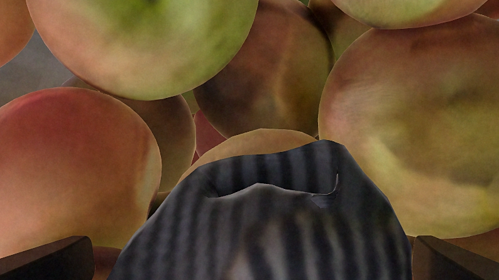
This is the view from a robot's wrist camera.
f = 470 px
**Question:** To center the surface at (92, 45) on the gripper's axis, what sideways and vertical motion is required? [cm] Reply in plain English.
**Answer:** I'd say 4.9 cm to the left and 5.1 cm up.

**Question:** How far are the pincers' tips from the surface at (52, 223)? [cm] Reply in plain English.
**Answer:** I estimate 6.6 cm.

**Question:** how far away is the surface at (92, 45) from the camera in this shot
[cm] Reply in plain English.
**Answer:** Its depth is about 13.7 cm.

